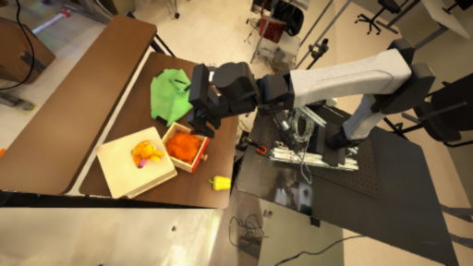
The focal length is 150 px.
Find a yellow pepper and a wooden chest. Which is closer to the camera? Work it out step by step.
Yellow pepper: pixel (221, 182), depth ≈ 50.1 cm
Wooden chest: pixel (115, 151), depth ≈ 39.5 cm
Comparison: 39.5 < 50.1
Closer: wooden chest
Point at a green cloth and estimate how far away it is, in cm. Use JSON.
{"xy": [172, 91], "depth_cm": 62.6}
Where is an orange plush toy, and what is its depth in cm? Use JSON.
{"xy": [150, 148], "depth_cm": 39.3}
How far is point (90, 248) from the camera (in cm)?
88.4
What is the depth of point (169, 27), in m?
1.763
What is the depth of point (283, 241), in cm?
117.3
